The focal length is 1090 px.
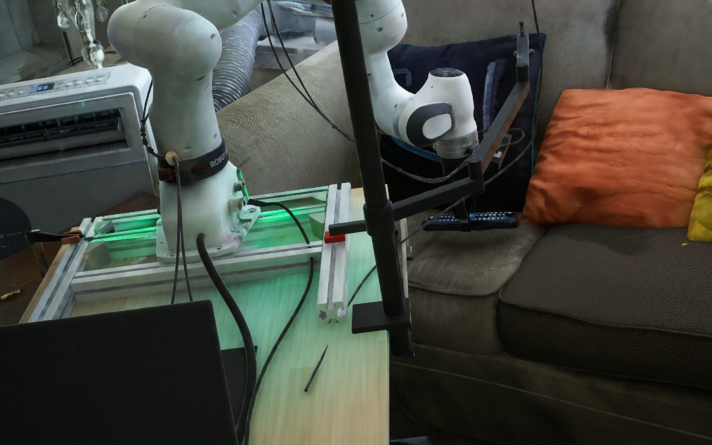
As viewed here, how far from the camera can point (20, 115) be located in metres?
2.52

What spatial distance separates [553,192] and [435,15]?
60.9 cm

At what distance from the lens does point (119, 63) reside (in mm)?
3464

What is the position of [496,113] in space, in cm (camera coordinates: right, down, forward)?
(31.2, -24.2, 243.4)

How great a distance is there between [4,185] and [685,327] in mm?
1573

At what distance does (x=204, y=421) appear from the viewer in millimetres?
1258

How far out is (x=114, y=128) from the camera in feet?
8.22

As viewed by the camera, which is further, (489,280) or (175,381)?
(489,280)

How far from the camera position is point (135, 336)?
4.071 feet

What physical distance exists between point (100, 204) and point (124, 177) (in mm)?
93

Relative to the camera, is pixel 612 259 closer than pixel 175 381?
No

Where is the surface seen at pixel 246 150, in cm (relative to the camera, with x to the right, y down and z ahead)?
(-24.6, -16.2, 246.1)

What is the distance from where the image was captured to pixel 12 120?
8.294 feet

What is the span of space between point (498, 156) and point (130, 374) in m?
1.15

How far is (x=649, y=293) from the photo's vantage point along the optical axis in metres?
2.04

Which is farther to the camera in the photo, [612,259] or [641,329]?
[612,259]

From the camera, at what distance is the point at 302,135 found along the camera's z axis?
256.7 centimetres
